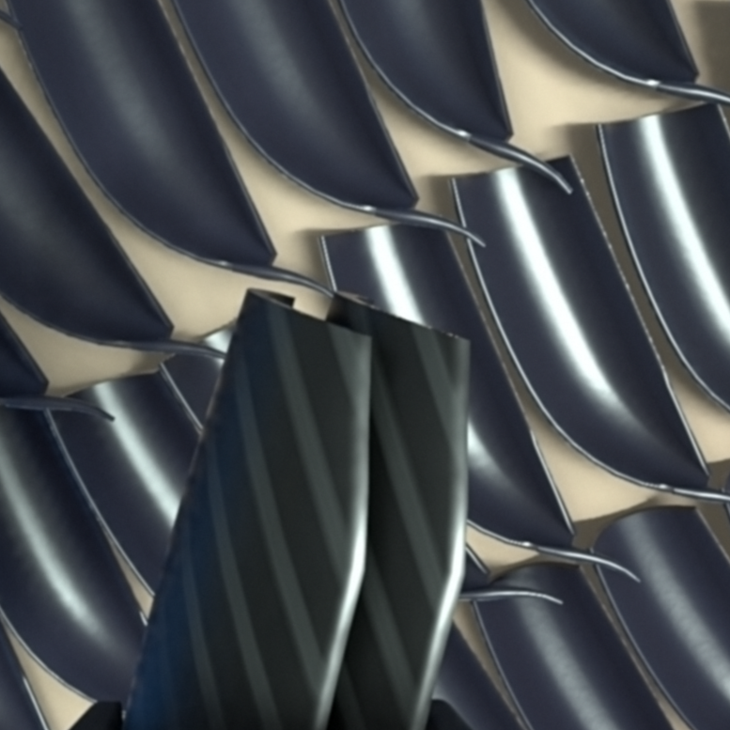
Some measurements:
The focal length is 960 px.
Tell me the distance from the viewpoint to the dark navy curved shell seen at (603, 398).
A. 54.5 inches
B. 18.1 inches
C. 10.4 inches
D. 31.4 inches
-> C. 10.4 inches
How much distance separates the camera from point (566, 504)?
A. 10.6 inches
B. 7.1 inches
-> A. 10.6 inches
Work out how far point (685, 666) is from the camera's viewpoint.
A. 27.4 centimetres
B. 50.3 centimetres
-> A. 27.4 centimetres
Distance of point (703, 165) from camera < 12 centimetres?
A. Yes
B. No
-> B. No
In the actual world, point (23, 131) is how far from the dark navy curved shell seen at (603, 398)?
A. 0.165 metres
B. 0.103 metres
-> A. 0.165 metres
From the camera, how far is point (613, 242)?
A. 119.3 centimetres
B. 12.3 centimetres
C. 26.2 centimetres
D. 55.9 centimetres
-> C. 26.2 centimetres
